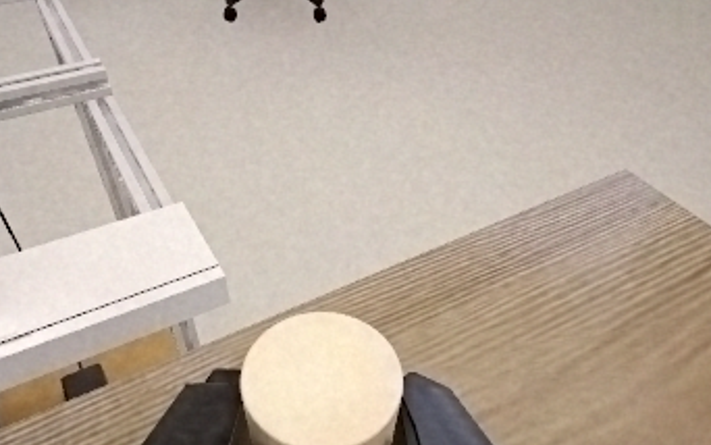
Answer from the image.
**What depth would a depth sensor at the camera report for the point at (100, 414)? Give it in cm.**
The estimated depth of the point at (100, 414) from the camera is 17.5 centimeters.

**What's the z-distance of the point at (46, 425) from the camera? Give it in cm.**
The point at (46, 425) appears at a camera distance of 17.0 centimeters.

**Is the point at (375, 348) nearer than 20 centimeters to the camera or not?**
yes

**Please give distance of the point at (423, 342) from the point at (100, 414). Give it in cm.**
The distance from the point at (423, 342) to the point at (100, 414) is 12.9 centimeters.

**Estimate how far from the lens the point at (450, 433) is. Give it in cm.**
In camera coordinates, the point at (450, 433) has a depth of 8.4 centimeters.

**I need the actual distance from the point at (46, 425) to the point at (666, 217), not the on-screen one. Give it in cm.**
In the real scene, the point at (46, 425) and the point at (666, 217) are separated by 30.5 centimeters, point to point.

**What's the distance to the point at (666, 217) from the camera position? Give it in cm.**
The distance from the camera to the point at (666, 217) is 28.4 centimeters.

